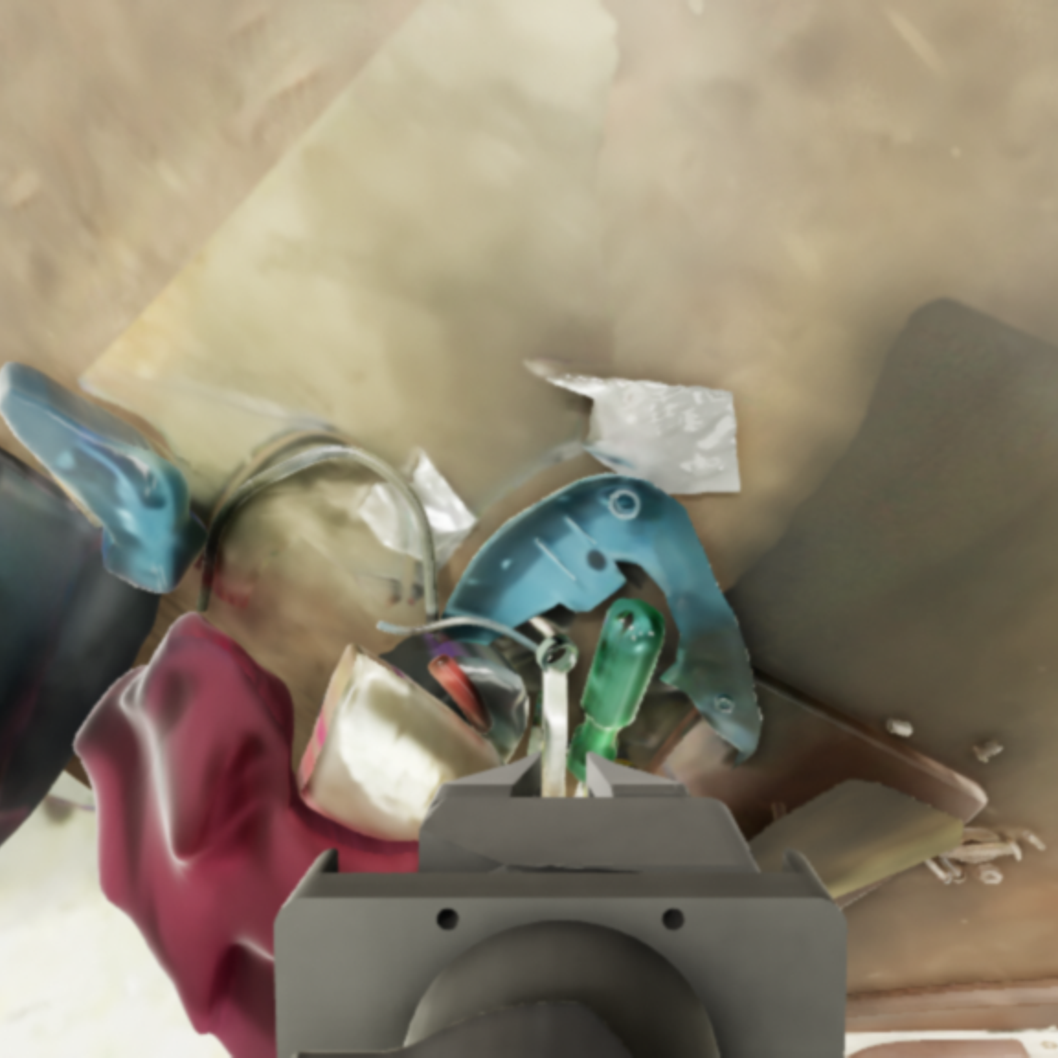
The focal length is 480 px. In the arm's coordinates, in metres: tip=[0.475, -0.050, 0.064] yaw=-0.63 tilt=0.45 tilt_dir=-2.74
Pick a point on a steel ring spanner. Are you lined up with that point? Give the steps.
Steel ring spanner: at (553, 715)
Spot straight below the gripper: (584, 698)
Gap right in the image ≈ -0.014 m
Gap up in the image ≈ -0.009 m
Image right, in the arm's axes = (cos(yaw), sin(yaw)) = (cos(-0.63), sin(-0.63)) = (0.808, -0.589)
Image up, in the arm's axes = (-sin(yaw), cos(yaw)) = (0.589, 0.808)
Move = gap right * image right + gap up * image up = -0.014 * (0.808, -0.589) + (-0.009) * (0.589, 0.808) = (-0.017, 0.001) m
Goal = tip + move = (0.475, -0.050) + (-0.017, 0.001) = (0.458, -0.049) m
Length of the move = sqrt((-0.017)^2 + 0.001^2) = 0.017 m
Lined up (within 0.02 m)? 0.017 < 0.02, so yes
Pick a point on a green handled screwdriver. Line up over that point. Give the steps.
Green handled screwdriver: at (605, 704)
Spot straight below the gripper: (584, 698)
Gap right in the image ≈ 0.010 m
Gap up in the image ≈ 0.005 m
Image right, in the arm's axes = (cos(yaw), sin(yaw)) = (cos(-0.63), sin(-0.63)) = (0.808, -0.589)
Image up, in the arm's axes = (-sin(yaw), cos(yaw)) = (0.589, 0.808)
Move = gap right * image right + gap up * image up = 0.010 * (0.808, -0.589) + 0.005 * (0.589, 0.808) = (0.011, -0.002) m
Goal = tip + move = (0.475, -0.050) + (0.011, -0.002) = (0.486, -0.052) m
Length of the move = sqrt(0.011^2 + (-0.002)^2) = 0.011 m
Lined up to begin with (within 0.02 m)? 0.011 < 0.02, so yes
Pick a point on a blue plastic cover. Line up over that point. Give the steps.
Blue plastic cover: at (627, 524)
Spot straight below the gripper: (584, 698)
Gap right in the image ≈ 0.013 m
Gap up in the image ≈ 0.081 m
Image right, in the arm's axes = (cos(yaw), sin(yaw)) = (cos(-0.63), sin(-0.63)) = (0.808, -0.589)
Image up, in the arm's axes = (-sin(yaw), cos(yaw)) = (0.589, 0.808)
Move = gap right * image right + gap up * image up = 0.013 * (0.808, -0.589) + 0.081 * (0.589, 0.808) = (0.058, 0.058) m
Goal = tip + move = (0.475, -0.050) + (0.058, 0.058) = (0.533, 0.008) m
Length of the move = sqrt(0.058^2 + 0.058^2) = 0.082 m
Lined up to begin with (within 0.02 m)? 0.082 >= 0.02, so no
